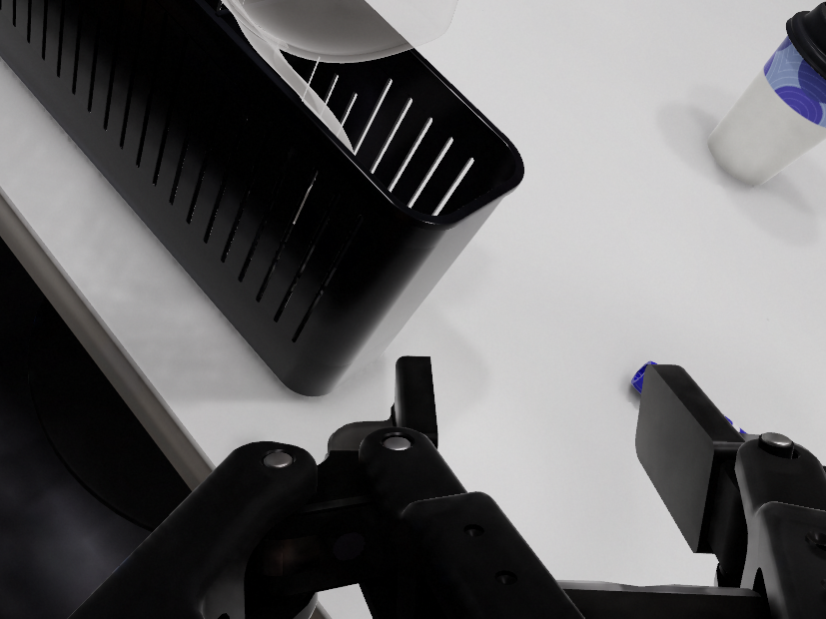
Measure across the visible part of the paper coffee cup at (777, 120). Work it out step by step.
Real size ~ 5.7 cm
Edges: (743, 91), (810, 149)
Size in the image = sqrt((810 - 743)**2 + (149 - 91)**2) = 89 px
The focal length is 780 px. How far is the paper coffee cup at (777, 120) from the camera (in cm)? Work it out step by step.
Distance = focal length * real size / size in the image = 780 * 5.7 / 89 = 50.0 cm
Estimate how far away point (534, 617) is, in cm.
8.0
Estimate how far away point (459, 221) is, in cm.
22.3
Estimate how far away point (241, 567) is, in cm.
9.9
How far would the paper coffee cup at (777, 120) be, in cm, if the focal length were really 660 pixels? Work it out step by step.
Distance = focal length * real size / size in the image = 660 * 5.7 / 89 = 42.3 cm
